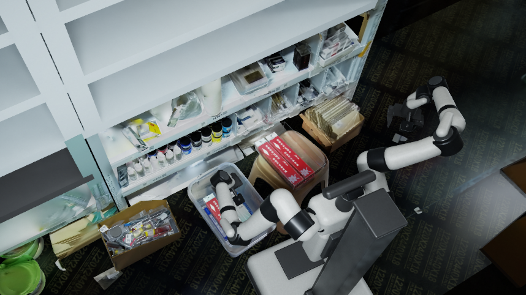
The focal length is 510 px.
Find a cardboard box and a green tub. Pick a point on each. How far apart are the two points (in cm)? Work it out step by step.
Cardboard box: pixel (124, 256), depth ≈ 253.9 cm
Green tub: pixel (30, 277), depth ≈ 252.1 cm
Offset in the image plane ≈ 47.3 cm
Depth offset = 253.9 - 252.1 = 1.8 cm
Total distance = √(offset in the image plane² + depth offset²) = √(47.3² + 1.8²) = 47.3 cm
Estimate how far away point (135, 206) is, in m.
2.625
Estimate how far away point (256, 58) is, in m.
2.198
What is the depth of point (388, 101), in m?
3.160
